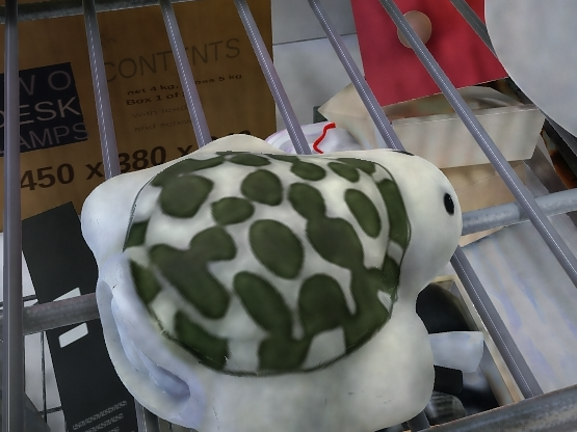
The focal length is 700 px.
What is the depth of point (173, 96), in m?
1.003
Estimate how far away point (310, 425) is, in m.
0.089
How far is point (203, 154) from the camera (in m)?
0.118
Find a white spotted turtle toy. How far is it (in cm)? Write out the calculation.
Pixel: (190, 255)
Edges: (96, 282), (430, 282)
Apparent size = 430 - 96 = 334 px
True size ≈ 5.0 cm
Depth = focal length × true size / apparent size = 700 × 5.0 / 334 = 10.5 cm
